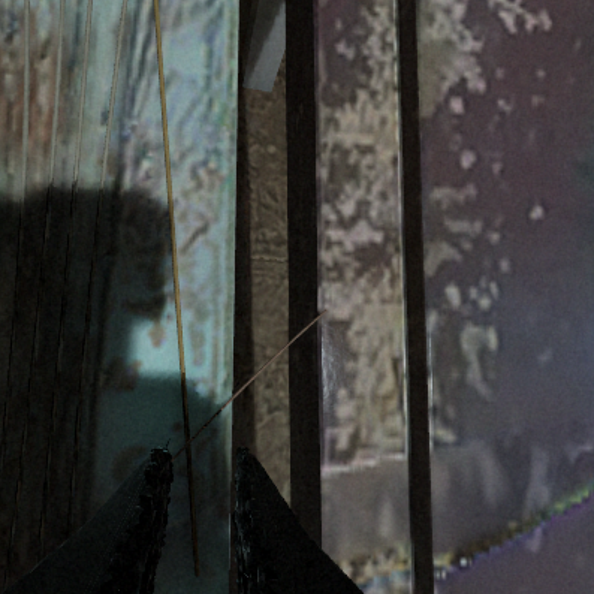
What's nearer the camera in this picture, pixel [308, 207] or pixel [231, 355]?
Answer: pixel [231, 355]
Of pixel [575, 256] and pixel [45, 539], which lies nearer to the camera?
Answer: pixel [45, 539]
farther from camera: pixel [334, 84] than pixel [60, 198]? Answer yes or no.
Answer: yes
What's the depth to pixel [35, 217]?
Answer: about 10.1 centimeters
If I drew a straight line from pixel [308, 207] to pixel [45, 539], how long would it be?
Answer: about 15.7 centimeters
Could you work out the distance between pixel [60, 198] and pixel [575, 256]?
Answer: about 19.4 centimeters
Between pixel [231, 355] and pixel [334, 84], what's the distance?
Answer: about 11.6 centimeters
